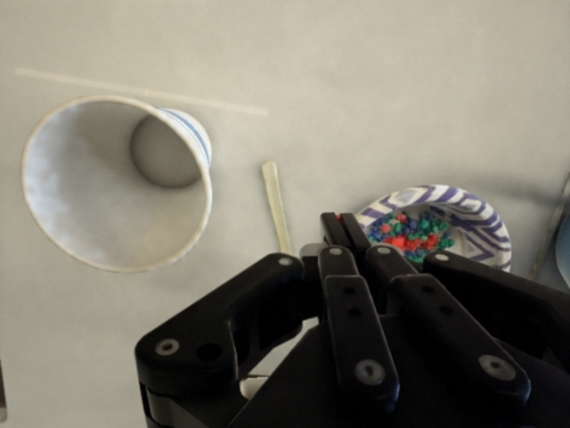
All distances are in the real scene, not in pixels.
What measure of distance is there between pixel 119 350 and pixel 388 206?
27.7 centimetres

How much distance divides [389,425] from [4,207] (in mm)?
329

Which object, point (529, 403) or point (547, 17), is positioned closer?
point (529, 403)

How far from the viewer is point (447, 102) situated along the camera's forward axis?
280 millimetres

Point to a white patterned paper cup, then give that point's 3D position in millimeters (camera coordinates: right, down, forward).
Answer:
(127,208), at (-103, -4, 236)

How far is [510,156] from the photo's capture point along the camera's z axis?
11.72 inches

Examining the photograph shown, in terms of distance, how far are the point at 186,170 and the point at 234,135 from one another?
46 mm

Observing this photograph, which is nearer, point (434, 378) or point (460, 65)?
point (434, 378)

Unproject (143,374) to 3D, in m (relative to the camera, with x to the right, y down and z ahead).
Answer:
(-0.032, 0.036, 0.082)

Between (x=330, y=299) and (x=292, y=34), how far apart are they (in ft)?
0.727

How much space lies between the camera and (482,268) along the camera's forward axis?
0.115 meters

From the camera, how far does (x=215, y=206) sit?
29.7cm

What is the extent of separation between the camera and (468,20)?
0.855 ft

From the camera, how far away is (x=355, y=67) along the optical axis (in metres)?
0.267

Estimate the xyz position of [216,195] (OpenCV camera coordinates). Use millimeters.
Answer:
(-55, -15, 294)

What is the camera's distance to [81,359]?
0.340 m

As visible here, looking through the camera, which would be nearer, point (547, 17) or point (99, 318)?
point (547, 17)

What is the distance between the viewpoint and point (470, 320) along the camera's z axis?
0.281ft
